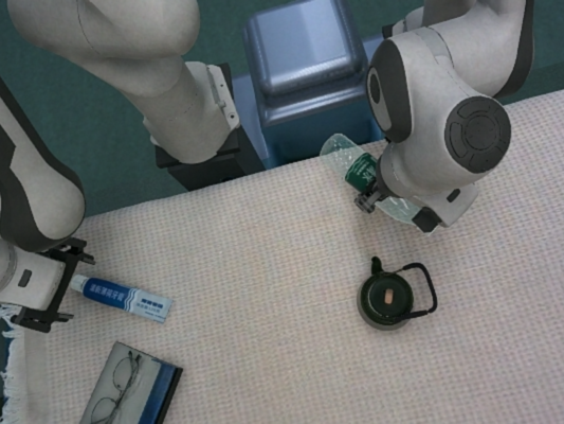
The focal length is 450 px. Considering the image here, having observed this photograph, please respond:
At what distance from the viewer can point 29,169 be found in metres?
0.460

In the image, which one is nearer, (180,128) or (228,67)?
(180,128)

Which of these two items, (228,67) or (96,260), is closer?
(96,260)

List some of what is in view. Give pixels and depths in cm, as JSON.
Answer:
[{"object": "dark round container", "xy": [397, 323], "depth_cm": 69.9}, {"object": "dark round disc", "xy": [387, 295], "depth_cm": 69.4}, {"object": "clear plastic water bottle", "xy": [360, 165], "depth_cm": 72.3}, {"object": "black rimmed eyeglasses", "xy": [128, 373], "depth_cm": 78.9}]

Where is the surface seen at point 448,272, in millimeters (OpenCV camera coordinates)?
(285, 104, 756)

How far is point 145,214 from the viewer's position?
89.6 centimetres

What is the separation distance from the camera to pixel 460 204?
21.96 inches

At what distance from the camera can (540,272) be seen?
28.70 inches

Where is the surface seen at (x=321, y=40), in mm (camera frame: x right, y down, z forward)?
(80, -348, 911)

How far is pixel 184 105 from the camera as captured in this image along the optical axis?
758 mm

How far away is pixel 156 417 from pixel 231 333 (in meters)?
0.175

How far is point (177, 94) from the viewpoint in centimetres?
72.8

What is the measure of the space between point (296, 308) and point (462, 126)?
18.69 inches

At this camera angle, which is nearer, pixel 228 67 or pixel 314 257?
pixel 314 257

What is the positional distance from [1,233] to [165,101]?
1.082 feet

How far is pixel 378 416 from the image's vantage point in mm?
710

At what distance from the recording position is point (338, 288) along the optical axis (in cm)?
78.3

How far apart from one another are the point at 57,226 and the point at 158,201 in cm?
40.7
